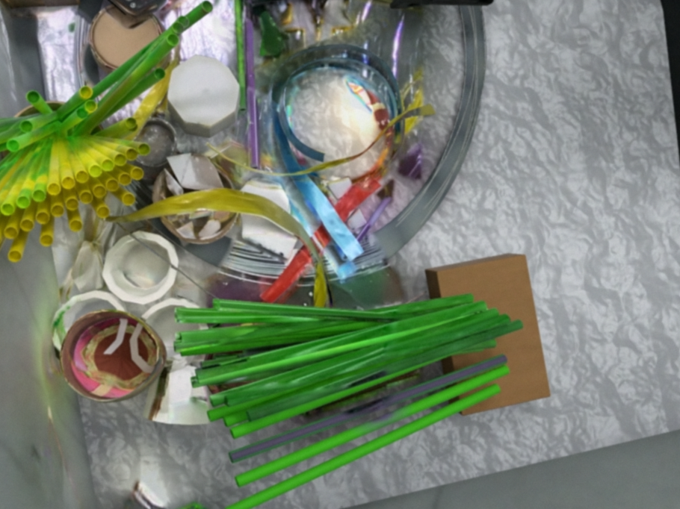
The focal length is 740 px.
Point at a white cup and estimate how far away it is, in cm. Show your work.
Pixel: (135, 284)
Edges: (106, 253), (163, 295)
Span in pixels = √((163 − 106)² + (295 − 253)²) = 71 px
True span ≈ 5.3 cm
Depth = focal length × true span ÷ span in pixels = 740 × 5.3 ÷ 71 = 55.2 cm
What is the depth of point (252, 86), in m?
0.617
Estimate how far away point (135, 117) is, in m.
0.592
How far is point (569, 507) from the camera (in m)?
0.552
